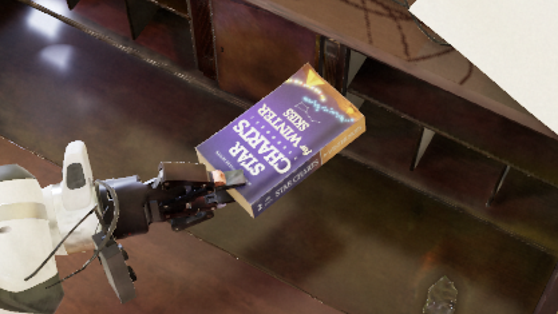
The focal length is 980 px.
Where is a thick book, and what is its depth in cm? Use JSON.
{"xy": [299, 127], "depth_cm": 123.2}
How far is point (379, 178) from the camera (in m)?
1.433
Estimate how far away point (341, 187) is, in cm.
142.7
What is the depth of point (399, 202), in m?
1.416
